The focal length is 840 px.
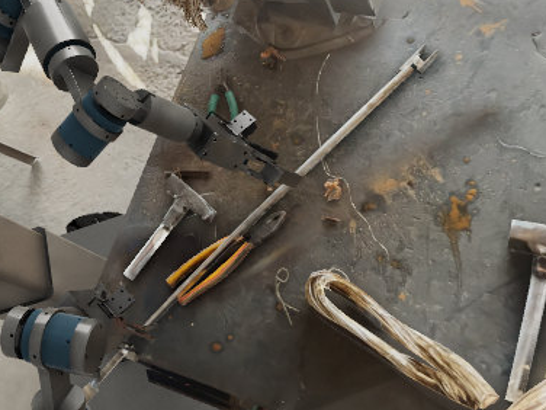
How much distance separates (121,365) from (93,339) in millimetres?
1143

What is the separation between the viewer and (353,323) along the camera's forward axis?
122.2cm

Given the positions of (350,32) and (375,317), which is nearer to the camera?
(375,317)

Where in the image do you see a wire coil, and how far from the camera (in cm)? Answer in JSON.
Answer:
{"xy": [456, 381], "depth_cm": 114.8}

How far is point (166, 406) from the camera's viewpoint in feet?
6.364

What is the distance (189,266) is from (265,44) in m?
0.393

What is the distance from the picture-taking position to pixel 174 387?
51.76 inches

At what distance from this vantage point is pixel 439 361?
115.9 centimetres

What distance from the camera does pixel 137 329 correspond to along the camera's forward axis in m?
1.174

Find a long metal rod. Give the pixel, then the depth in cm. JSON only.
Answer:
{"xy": [328, 147], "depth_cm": 132.6}

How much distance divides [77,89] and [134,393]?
1131mm

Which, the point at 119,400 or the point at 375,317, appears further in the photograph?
the point at 119,400

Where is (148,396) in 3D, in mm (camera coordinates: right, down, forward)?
(-291, 446, 1958)

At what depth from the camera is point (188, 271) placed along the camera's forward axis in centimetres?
133.6

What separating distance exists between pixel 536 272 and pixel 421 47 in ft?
1.307

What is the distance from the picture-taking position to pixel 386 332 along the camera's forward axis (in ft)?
3.961

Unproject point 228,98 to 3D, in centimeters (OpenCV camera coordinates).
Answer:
(-7.5, -18.0, 140.6)

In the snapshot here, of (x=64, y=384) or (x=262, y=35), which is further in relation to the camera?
(x=262, y=35)

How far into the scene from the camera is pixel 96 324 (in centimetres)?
89.5
